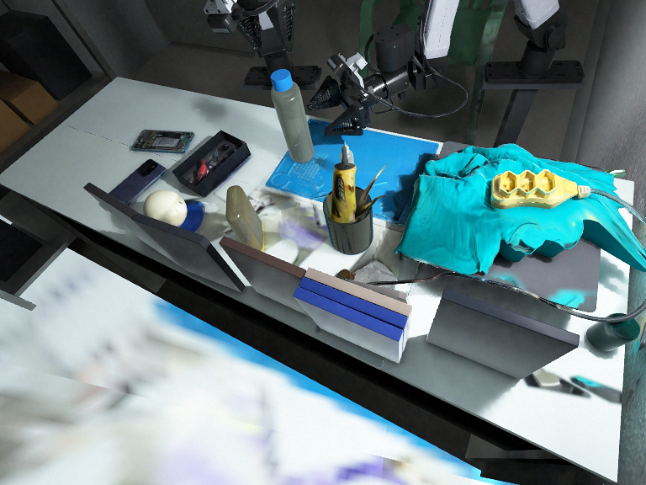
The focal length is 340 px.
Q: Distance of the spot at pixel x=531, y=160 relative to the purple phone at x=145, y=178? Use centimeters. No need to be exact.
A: 80 centimetres
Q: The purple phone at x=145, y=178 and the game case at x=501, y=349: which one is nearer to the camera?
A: the game case
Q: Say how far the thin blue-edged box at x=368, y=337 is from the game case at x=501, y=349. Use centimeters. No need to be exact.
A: 17 centimetres
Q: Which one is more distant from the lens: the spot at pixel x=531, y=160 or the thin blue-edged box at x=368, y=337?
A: the spot at pixel x=531, y=160
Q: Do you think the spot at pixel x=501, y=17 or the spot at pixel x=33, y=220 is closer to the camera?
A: the spot at pixel x=501, y=17
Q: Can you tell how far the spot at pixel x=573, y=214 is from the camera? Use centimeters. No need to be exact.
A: 47 centimetres
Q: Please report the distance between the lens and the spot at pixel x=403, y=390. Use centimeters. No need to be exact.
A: 70 centimetres
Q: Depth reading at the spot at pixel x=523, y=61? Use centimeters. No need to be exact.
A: 76 centimetres
